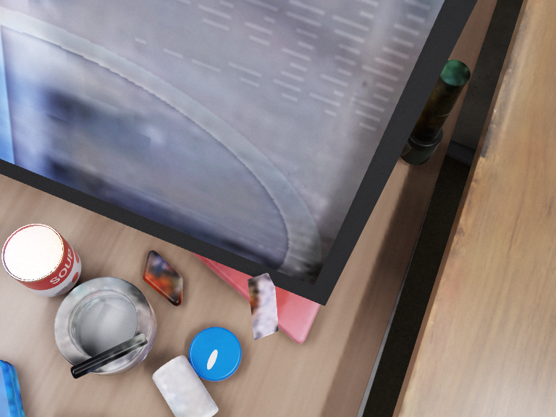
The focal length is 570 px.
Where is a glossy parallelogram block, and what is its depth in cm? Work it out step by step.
Position in the image: (158, 281)
Endpoints: (145, 261), (182, 298)
Size in the image = sqrt((182 - 145)**2 + (298 - 261)**2) = 52 px
Actual size ~ 6.6 cm
Depth = focal length * actual size / size in the image = 570 * 6.6 / 52 = 72.3 cm
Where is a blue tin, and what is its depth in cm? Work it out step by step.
Position in the image: (211, 352)
Endpoints: (215, 326), (215, 381)
Size in the image = 381 - 326 = 55 px
Actual size ~ 6.3 cm
Depth = focal length * actual size / size in the image = 570 * 6.3 / 55 = 65.3 cm
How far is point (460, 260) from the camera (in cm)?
63.1
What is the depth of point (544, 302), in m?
0.620
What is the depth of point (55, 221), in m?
0.739
